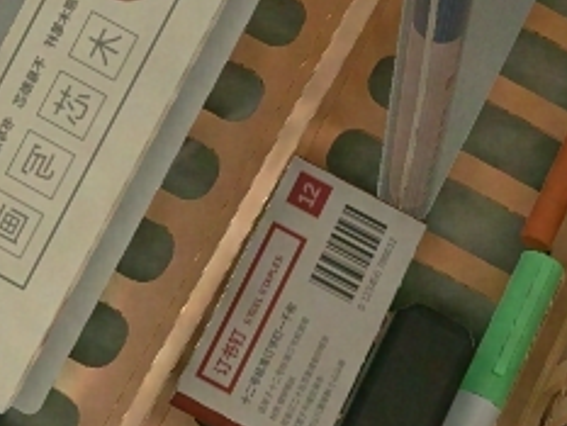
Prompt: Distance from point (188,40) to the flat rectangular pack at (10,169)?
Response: It comes to 4.9 cm.

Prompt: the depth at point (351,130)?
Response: It's 45.4 cm away.

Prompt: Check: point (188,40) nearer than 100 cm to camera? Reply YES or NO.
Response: YES.

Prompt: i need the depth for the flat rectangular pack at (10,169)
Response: Its depth is about 39.5 cm.

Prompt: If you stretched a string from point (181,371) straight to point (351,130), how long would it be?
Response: I get 7.8 cm.

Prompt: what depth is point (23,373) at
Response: Point (23,373) sits about 39.5 cm away.

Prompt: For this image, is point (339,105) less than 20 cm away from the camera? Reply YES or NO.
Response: NO.

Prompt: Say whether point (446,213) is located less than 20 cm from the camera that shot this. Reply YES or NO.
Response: NO.

